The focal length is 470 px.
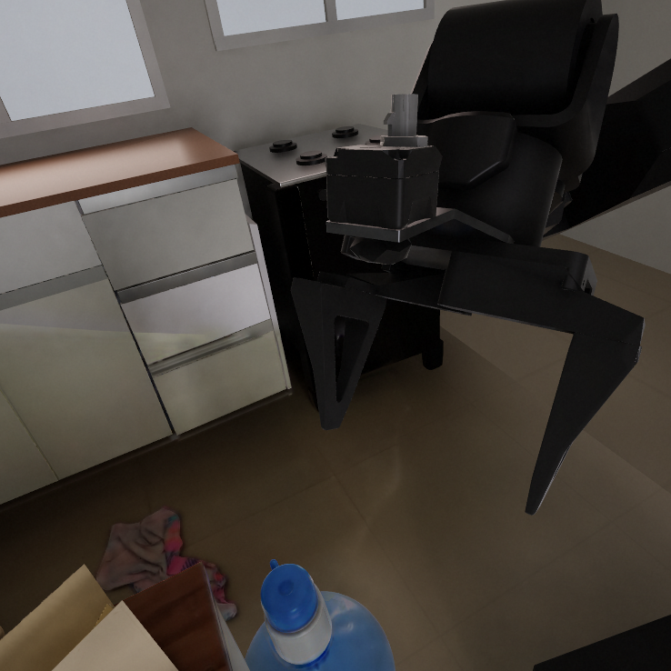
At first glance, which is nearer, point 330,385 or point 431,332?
point 330,385

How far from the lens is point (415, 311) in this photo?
1764 millimetres

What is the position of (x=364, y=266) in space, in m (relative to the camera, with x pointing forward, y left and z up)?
(1.581, -0.097, 0.231)

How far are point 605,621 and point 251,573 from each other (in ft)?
2.955

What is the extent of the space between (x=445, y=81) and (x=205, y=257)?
1.254 m

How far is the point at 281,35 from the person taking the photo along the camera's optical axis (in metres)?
1.740

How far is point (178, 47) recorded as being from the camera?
5.410 ft

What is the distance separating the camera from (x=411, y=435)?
5.507ft

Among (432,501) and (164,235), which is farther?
(432,501)

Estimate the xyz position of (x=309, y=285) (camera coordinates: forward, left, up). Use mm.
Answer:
(220, 12, 23)

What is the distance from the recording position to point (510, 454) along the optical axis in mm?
1558

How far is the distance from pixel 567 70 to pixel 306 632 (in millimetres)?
755

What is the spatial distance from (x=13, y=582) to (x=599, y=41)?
5.952ft

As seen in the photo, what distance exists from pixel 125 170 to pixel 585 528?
1.605 metres

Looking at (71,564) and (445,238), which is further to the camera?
(71,564)

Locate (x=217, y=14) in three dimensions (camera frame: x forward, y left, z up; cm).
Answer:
(162.7, 40.8, 111.6)

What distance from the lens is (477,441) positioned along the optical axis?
5.314ft

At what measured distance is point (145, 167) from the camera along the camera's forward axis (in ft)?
4.167

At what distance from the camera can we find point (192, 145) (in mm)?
1468

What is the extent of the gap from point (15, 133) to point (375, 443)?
158.3 centimetres

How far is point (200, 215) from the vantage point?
1.311 m

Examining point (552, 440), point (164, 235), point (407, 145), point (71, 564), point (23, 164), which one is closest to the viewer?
point (407, 145)

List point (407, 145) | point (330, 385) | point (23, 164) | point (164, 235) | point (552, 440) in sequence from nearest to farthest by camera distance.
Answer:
point (407, 145) < point (552, 440) < point (330, 385) < point (164, 235) < point (23, 164)
